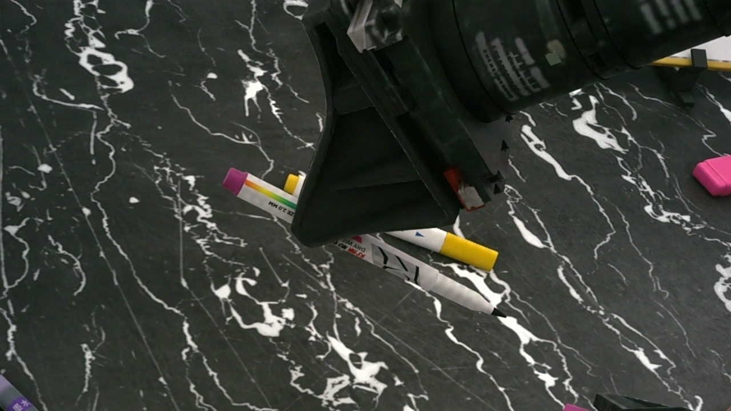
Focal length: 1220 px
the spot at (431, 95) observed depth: 426mm.
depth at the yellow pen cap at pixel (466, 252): 670mm.
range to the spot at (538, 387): 620mm.
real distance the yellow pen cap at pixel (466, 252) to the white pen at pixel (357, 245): 163mm.
